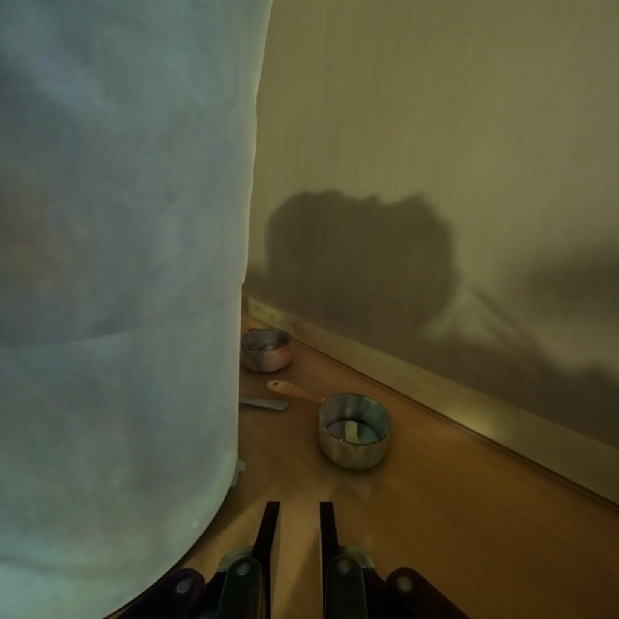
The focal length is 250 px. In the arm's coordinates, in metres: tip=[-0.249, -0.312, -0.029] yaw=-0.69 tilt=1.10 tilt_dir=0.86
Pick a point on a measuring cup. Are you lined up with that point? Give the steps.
Measuring cup: pixel (256, 339)
Spot straight below the gripper: (298, 576)
Offset right in the picture ~ -0.074 m
Offset up in the picture ~ 0.262 m
Picture right, in the arm's axes = (cos(yaw), sin(yaw)) = (cos(-0.69), sin(-0.69)) = (0.771, -0.637)
Picture up, in the arm's axes = (-sin(yaw), cos(yaw)) = (0.637, 0.771)
Move = offset right * picture right + offset up * picture up = -0.074 * (0.771, -0.637) + 0.262 * (0.637, 0.771) = (0.110, 0.249) m
Goal = tip + move = (-0.249, -0.312) + (0.110, 0.249) = (-0.139, -0.063) m
Length of the move = sqrt(0.110**2 + 0.249**2) = 0.272 m
Lined up (within 0.02 m)? 0.272 >= 0.02, so no
